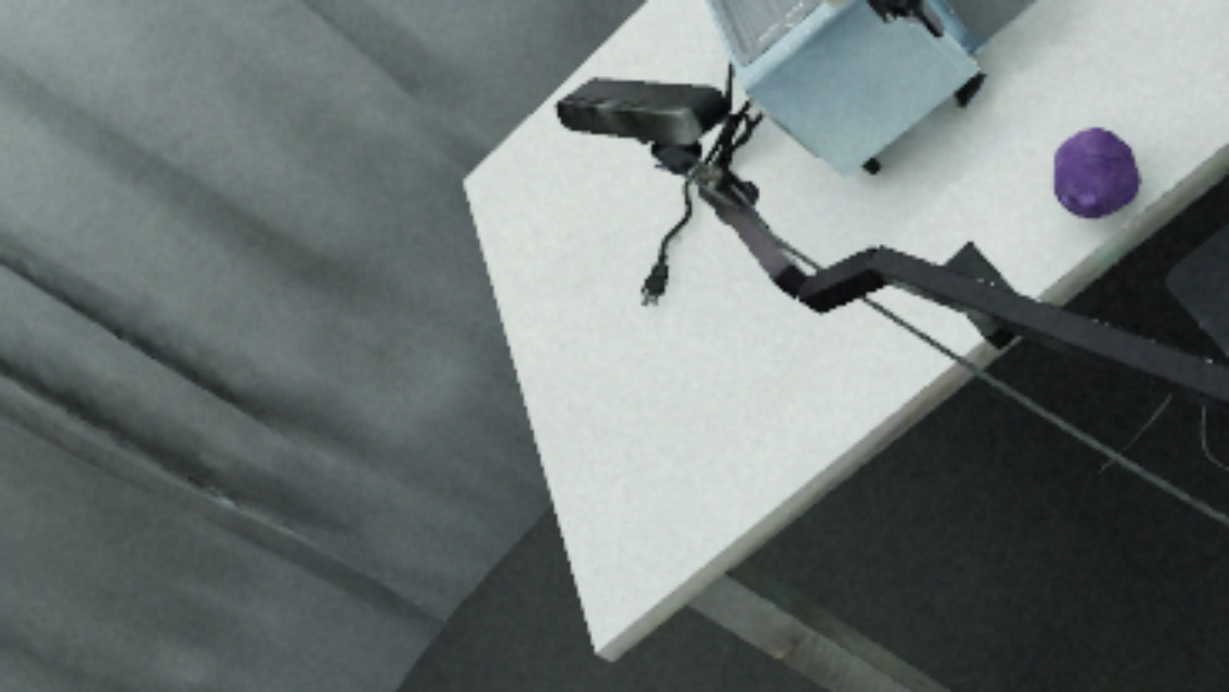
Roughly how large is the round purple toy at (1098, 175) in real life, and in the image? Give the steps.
Actual size ≈ 8.5 cm
Endpoints: (1098, 127), (1098, 218)
Size in the image = 218 - 127 = 91 px
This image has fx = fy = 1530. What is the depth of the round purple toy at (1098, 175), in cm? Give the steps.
Depth = focal length × actual size / size in the image = 1530 × 8.5 / 91 = 142.9 cm
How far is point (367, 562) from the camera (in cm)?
295.8
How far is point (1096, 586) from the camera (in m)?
2.07
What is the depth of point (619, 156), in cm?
203.8
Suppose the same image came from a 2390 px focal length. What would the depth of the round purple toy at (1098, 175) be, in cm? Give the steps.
Depth = focal length × actual size / size in the image = 2390 × 8.5 / 91 = 223.2 cm
